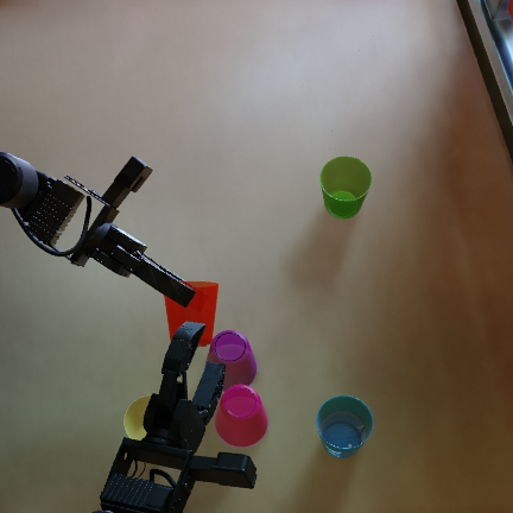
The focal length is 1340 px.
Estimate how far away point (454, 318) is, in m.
1.99
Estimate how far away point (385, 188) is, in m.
2.10
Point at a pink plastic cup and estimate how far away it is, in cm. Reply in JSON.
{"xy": [246, 410], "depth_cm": 187.4}
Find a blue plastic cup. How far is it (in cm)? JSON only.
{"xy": [353, 418], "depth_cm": 189.9}
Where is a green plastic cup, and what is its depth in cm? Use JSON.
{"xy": [337, 173], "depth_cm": 206.8}
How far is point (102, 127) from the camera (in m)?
2.20
